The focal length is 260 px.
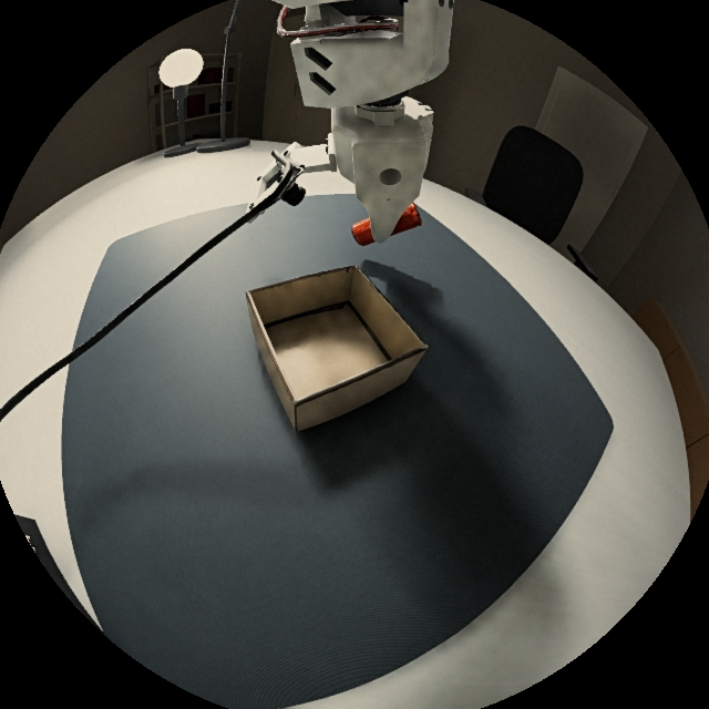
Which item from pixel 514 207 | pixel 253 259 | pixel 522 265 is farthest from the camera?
pixel 514 207

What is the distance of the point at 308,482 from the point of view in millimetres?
102

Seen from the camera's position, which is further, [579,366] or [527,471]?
[579,366]

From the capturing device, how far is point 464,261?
23.8 centimetres

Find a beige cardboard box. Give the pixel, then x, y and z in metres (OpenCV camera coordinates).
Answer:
[306, 334], at (-0.027, -0.011, 0.141)

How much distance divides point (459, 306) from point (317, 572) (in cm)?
19.6

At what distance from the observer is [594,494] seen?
11.2cm

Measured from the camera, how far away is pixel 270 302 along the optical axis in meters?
0.13

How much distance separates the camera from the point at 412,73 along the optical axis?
0.05 m

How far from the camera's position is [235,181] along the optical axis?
0.30 metres

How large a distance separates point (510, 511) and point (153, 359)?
21.8cm

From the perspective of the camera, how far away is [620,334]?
266 millimetres

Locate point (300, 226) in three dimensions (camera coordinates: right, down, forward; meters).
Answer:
(-0.051, -0.122, 0.224)

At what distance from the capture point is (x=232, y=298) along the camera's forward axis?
15.6 cm

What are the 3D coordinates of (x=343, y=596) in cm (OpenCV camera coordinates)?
(-0.4, 10.0, 7.4)

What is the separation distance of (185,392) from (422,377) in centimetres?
13.1

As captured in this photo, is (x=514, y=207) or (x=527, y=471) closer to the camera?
(x=527, y=471)

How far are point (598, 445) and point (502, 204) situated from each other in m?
1.24
